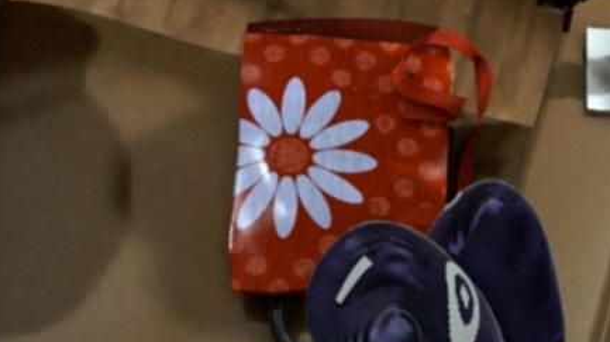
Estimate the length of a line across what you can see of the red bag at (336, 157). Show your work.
Real size ≈ 22.7 cm
Opposite edges: (238, 150), (473, 167)
Size in pixels = √((473 − 238)² + (167 − 150)²) = 236 px
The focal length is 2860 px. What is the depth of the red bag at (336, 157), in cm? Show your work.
Depth = focal length × real size ÷ size in pixels = 2860 × 22.7 ÷ 236 = 275.1 cm
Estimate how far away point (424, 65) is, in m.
2.790
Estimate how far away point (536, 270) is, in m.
2.116
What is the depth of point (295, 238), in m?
2.676
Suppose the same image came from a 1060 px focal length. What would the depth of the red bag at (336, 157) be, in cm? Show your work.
Depth = focal length × real size ÷ size in pixels = 1060 × 22.7 ÷ 236 = 102.0 cm
